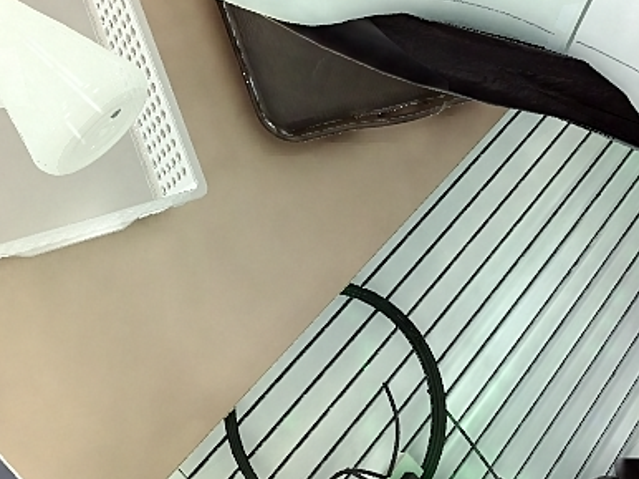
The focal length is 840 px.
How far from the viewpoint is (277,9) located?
0.271 metres

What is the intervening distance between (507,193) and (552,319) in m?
0.158

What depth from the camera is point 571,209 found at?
1082 millimetres

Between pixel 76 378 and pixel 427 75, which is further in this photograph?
pixel 76 378

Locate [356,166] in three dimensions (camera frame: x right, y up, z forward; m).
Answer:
(0.034, 0.068, 0.778)

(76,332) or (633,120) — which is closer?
(633,120)

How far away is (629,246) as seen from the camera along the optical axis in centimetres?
111.0

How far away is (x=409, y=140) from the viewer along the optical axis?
2.665 feet

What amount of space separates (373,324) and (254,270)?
24.8 cm

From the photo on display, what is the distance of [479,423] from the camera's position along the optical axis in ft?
3.116

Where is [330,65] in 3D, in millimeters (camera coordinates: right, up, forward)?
(10, 164, 784)

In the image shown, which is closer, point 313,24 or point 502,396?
point 313,24

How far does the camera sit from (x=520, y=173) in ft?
3.478

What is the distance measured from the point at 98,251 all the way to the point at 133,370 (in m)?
0.097

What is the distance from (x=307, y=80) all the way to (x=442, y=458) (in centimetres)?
43.1

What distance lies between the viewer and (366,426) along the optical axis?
88.9 centimetres

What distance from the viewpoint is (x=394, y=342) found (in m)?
0.926

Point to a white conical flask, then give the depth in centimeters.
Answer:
(88, 93), 56.5 centimeters
